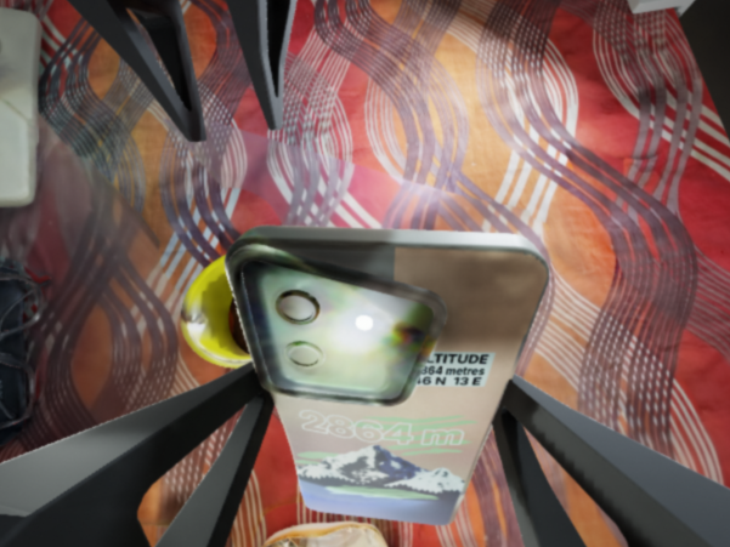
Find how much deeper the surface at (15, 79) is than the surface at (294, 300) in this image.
Approx. 23.6 cm.
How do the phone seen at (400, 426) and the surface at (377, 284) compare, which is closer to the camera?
The surface at (377, 284).
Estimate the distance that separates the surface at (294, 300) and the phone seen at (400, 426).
Approx. 6.4 cm.
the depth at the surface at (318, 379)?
Approx. 9.3 cm.
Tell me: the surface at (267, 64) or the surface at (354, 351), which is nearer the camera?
The surface at (354, 351).
